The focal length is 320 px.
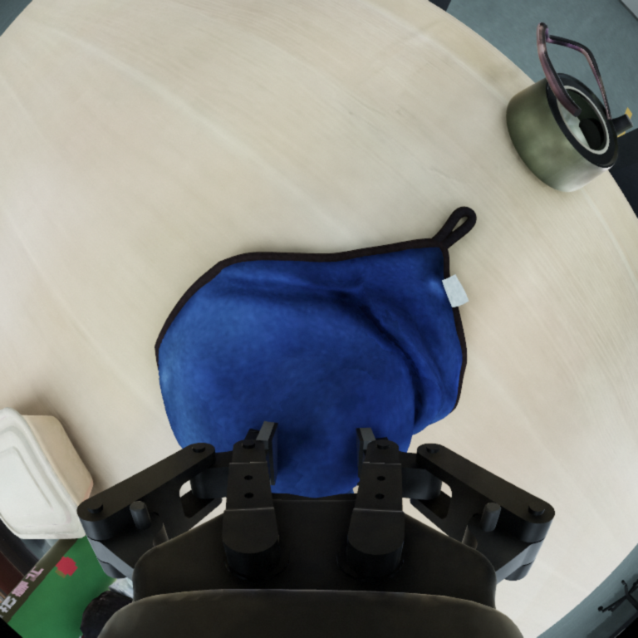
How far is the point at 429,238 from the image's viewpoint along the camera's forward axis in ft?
0.65

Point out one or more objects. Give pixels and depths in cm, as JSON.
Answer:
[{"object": "blue cloth", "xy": [379, 360], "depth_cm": 15.6}, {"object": "green cylindrical pot", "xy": [568, 153], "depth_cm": 14.9}]

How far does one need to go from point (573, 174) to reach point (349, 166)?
171 millimetres

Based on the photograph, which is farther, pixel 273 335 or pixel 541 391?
pixel 541 391

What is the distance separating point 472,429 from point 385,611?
0.23m

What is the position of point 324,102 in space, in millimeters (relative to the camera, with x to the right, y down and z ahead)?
(4, -155, 190)

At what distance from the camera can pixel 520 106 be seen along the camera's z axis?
0.548 ft

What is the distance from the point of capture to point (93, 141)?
0.626 feet

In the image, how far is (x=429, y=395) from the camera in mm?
151

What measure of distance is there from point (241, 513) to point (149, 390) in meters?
0.18

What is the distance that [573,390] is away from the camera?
21.0 centimetres

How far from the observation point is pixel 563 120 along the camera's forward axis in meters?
0.14

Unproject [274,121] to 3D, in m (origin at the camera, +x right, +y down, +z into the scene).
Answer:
(-0.031, -0.139, 0.192)

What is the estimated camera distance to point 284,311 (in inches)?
6.92

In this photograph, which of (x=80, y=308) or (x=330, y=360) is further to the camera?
(x=80, y=308)

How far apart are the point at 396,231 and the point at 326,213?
4.8cm

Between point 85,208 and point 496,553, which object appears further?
point 85,208

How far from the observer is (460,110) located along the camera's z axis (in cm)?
19.0
